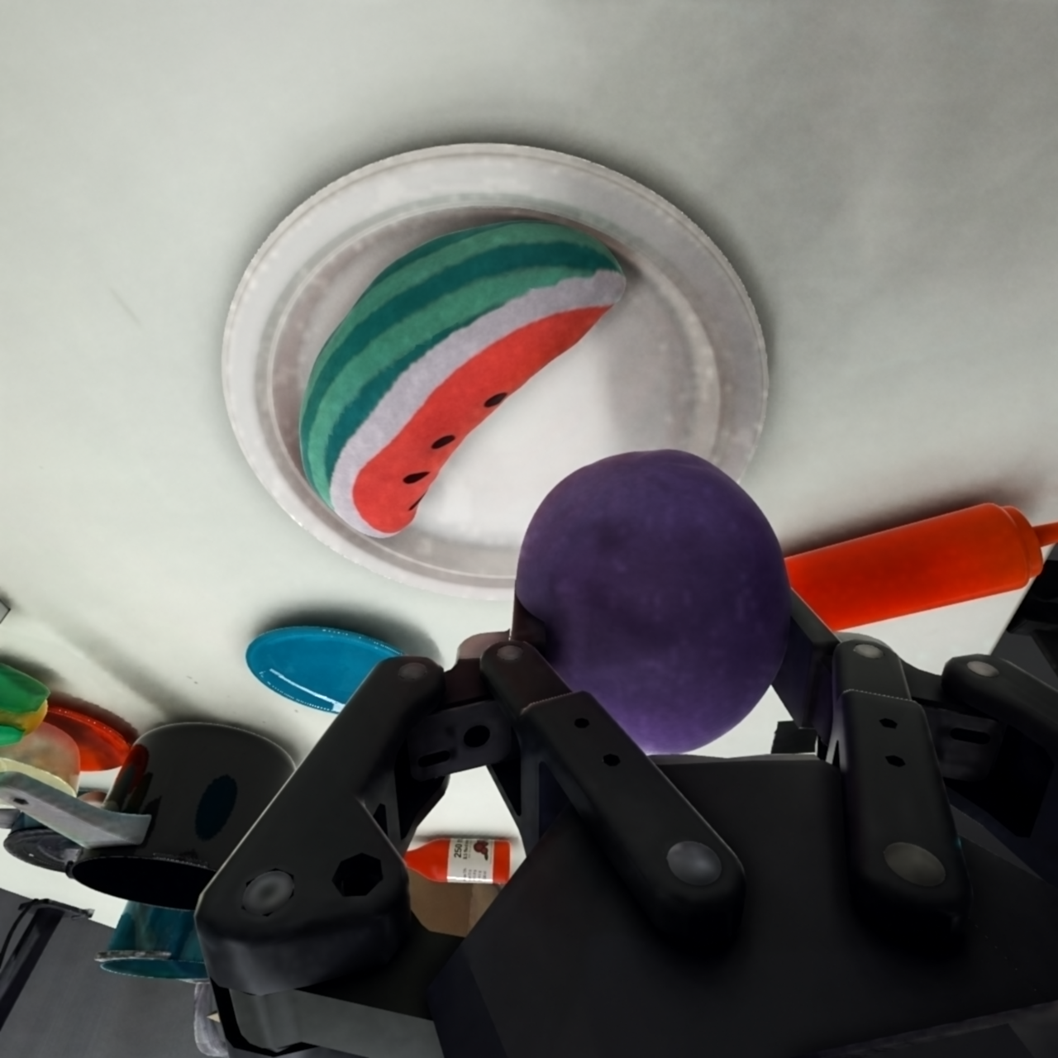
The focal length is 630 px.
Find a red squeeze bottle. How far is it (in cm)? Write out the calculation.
Pixel: (973, 546)
Edge pixels: (916, 522), (936, 608)
Span in the image = √((936 - 916)² + (608 - 522)²) = 88 px
Physical span ≈ 3.5 cm
Depth = focal length × physical span / span in the image = 630 × 3.5 / 88 = 25.1 cm
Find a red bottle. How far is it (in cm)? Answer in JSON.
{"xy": [450, 852], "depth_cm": 53.5}
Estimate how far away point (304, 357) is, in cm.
20.8
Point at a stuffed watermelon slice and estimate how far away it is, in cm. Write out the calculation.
Pixel: (430, 332)
Edge pixels: (369, 285), (499, 406)
Span in the image = √((499 - 369)² + (406 - 285)²) = 178 px
Physical span ≈ 4.8 cm
Depth = focal length × physical span / span in the image = 630 × 4.8 / 178 = 17.0 cm
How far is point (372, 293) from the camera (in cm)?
16.7
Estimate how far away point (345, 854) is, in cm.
7.8
